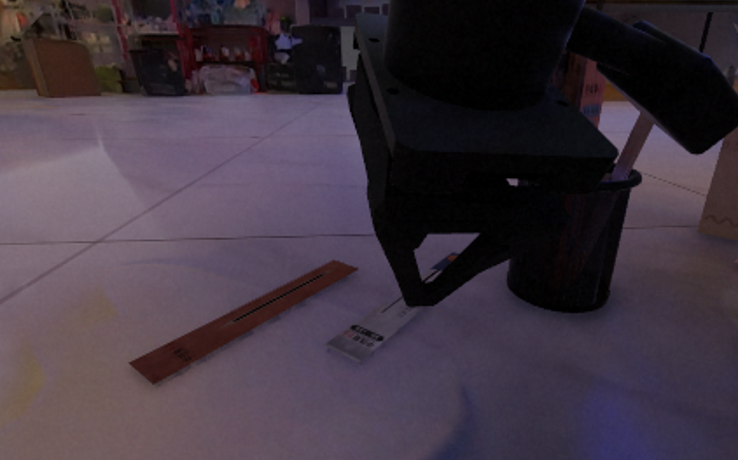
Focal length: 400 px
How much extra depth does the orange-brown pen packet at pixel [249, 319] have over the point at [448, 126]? About 0.197 metres.
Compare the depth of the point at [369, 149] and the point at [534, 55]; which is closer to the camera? The point at [534, 55].
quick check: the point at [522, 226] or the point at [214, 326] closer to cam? The point at [522, 226].
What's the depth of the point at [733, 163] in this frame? About 0.399 metres.
